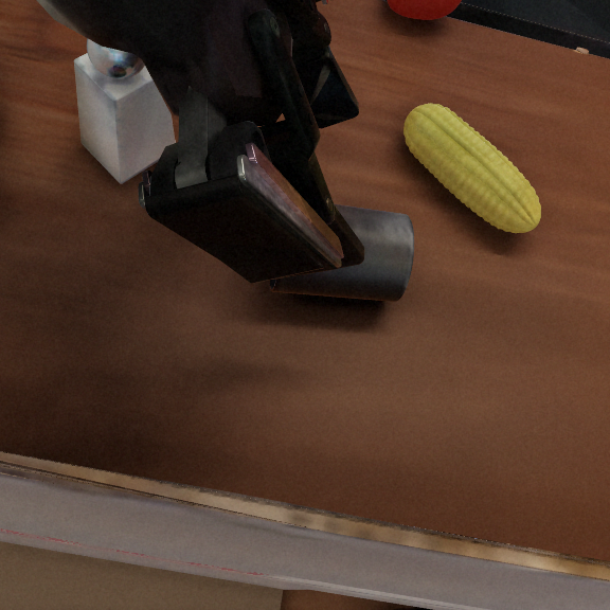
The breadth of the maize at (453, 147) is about 3.3 centimeters.
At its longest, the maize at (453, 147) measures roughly 9.1 centimeters.
